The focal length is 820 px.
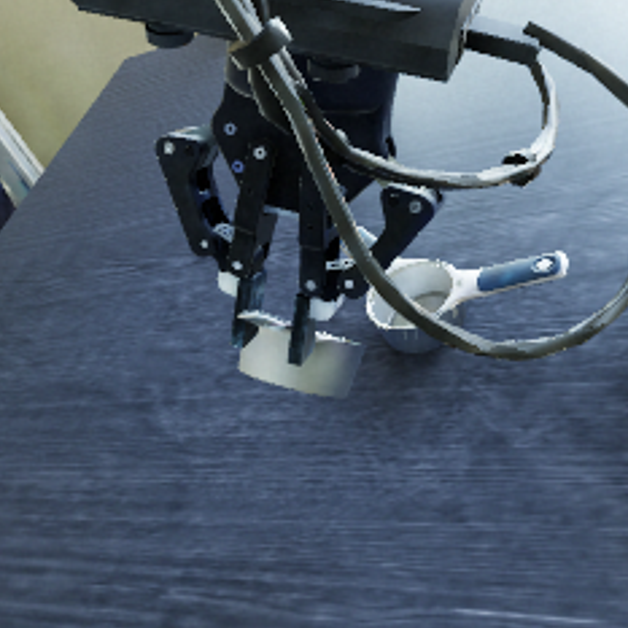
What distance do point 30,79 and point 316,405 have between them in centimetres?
166.1

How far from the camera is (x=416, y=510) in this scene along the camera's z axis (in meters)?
0.47

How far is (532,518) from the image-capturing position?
0.44 m

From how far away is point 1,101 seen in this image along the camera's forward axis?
6.634 feet

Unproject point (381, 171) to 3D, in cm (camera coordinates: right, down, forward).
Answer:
(1.8, -3.8, 22.7)

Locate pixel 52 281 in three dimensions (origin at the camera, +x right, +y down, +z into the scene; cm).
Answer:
(-27.2, -3.3, 84.1)

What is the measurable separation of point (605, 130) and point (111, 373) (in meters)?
0.44

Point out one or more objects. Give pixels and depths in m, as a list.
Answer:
- smallest metal measuring cup (545, 268): 0.524 m

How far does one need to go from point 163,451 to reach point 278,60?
1.456 ft

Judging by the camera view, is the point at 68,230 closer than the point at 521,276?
No

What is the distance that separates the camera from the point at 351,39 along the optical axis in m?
0.25

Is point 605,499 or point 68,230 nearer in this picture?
point 605,499

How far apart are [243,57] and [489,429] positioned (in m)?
0.35

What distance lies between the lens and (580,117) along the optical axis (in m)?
0.68

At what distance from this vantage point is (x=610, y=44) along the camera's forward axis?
74.0cm

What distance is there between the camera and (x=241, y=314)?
38.9 centimetres

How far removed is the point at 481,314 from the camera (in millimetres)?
568
